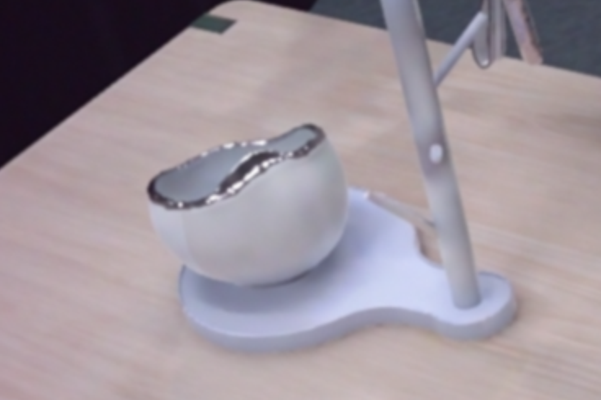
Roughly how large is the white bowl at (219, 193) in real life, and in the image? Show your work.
Actual span ≈ 13.0 cm
Edge pixels: (160, 238), (349, 191)
Apparent span = √((349 - 160)² + (238 - 191)²) = 195 px
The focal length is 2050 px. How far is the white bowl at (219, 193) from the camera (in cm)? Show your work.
Depth = focal length × actual span / apparent span = 2050 × 13.0 / 195 = 136.7 cm
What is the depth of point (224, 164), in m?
1.451
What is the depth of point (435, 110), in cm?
125.3
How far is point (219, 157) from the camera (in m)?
1.447
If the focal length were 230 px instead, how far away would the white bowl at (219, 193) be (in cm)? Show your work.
Depth = focal length × actual span / apparent span = 230 × 13.0 / 195 = 15.3 cm
